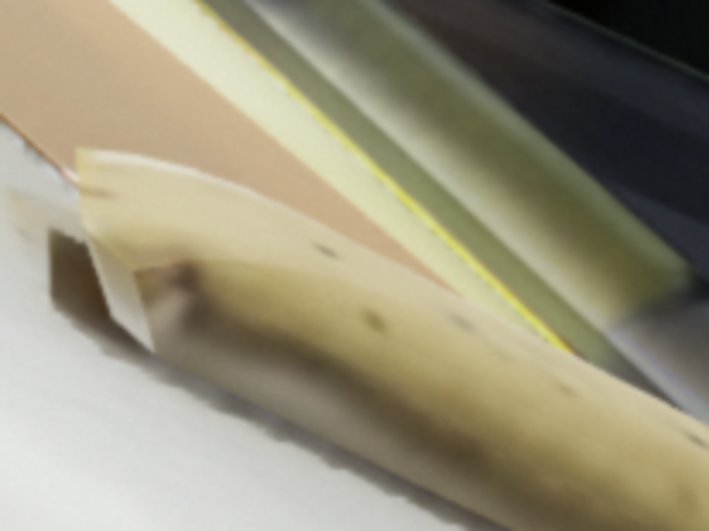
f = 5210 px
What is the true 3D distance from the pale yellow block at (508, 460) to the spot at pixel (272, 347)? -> 1.9 cm
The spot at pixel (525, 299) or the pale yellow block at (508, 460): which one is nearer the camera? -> the pale yellow block at (508, 460)
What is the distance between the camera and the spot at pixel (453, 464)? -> 35.3 cm
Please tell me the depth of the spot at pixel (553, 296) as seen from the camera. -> 42.7 cm
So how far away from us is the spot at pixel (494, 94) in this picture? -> 44.4 cm
